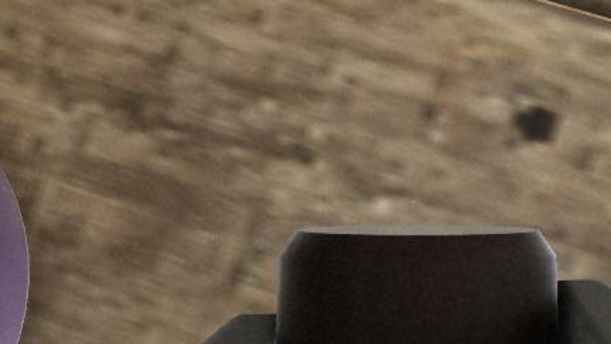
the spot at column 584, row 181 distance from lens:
18.0 centimeters
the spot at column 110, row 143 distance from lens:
19.5 centimeters
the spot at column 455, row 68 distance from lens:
18.7 centimeters
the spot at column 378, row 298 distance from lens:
6.5 centimeters
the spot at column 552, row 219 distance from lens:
18.0 centimeters
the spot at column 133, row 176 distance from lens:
19.3 centimeters
